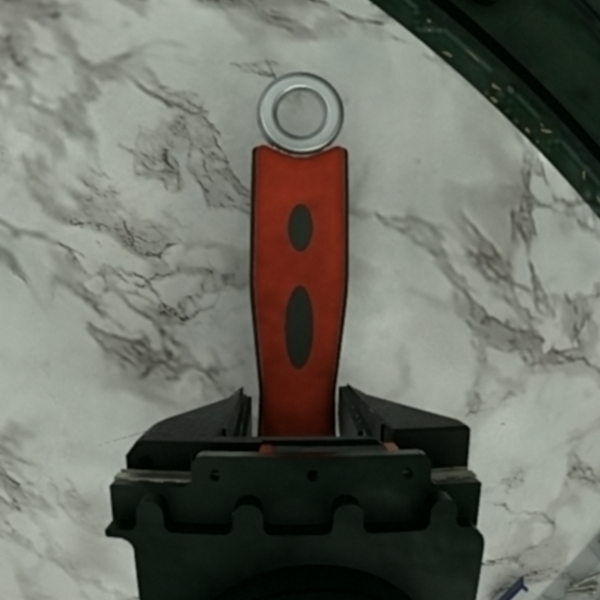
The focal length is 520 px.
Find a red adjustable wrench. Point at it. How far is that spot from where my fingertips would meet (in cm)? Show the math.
Where the fingertips would meet: pixel (296, 422), depth ≈ 19.9 cm
Red adjustable wrench: pixel (300, 290), depth ≈ 17.2 cm
Forward = object depth - fingertip depth = 17.2 - 19.9 = -2.7 cm
Right of the fingertips ≈ 0.0 cm
Down from the fingertips ≈ -4.9 cm
Distance = √(forward² + right² + down²) = √((-2.7)² + 0.0² + (-4.9)²) = 5.6 cm
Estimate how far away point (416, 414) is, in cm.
13.6
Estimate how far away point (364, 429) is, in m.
0.145
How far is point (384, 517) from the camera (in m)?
0.103
